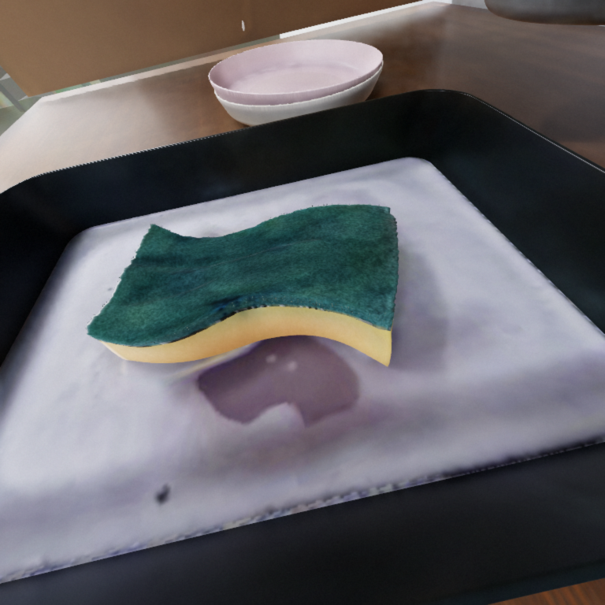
1. Compute the norm of the vector from the point at (23, 309) to the light pink plate located at (254, 83). In mm, please.
Around 325mm.
2. What is the direct line distance between the point at (85, 23) and the point at (47, 491), in mm?
Around 631mm.
3. Which one is more distant from the lens: the light pink plate located at (254, 83) or the point at (47, 491)?
The light pink plate located at (254, 83).
4. The point at (23, 309) or the point at (152, 381), which one's closer?
The point at (152, 381).
5. Measure the straight-line distance from the point at (119, 347) to the point at (150, 451). In mm, please.
Around 39mm.
